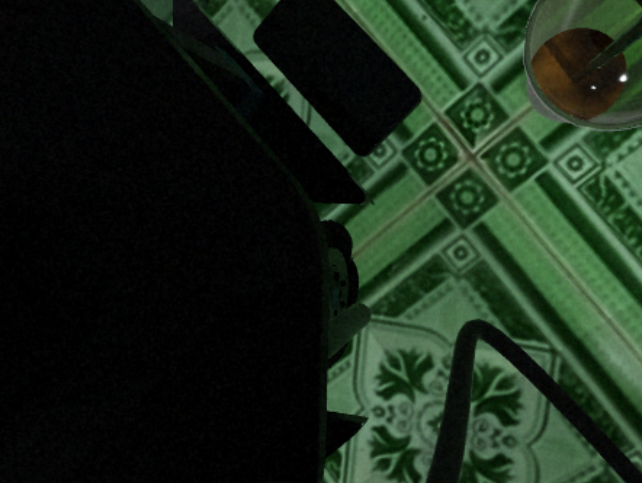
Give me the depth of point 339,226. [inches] 15.9 in
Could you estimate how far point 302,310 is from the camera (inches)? 8.6 in
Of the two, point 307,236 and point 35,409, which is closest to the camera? point 307,236
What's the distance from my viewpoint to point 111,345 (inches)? 10.7 in
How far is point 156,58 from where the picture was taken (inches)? 9.6 in
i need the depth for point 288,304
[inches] 8.7 in
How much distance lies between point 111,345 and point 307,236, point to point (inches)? 5.7 in
